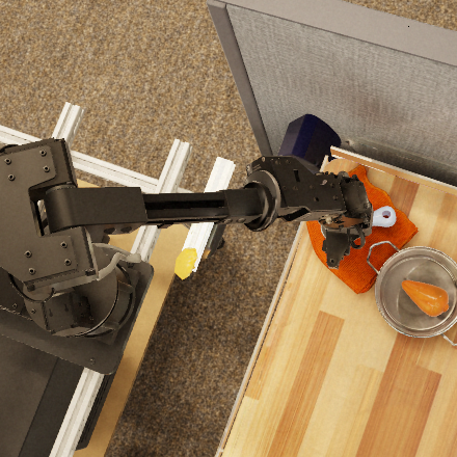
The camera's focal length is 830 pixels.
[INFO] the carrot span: 0.045 m.
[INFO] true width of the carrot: 0.028 m.
